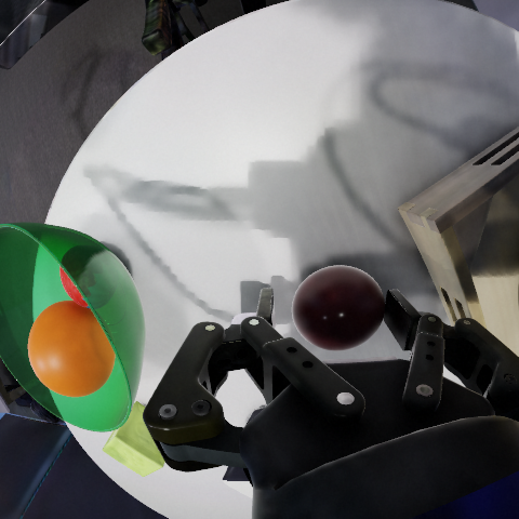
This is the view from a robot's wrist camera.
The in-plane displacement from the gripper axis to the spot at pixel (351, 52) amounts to 1.7 cm to the right and 16.1 cm up.
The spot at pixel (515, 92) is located 23.1 cm from the end effector's fingertips.
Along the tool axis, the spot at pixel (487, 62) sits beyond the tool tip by 2.0 cm.
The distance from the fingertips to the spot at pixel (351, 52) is 16.4 cm.
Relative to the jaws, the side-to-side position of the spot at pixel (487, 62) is 13.2 cm to the right.
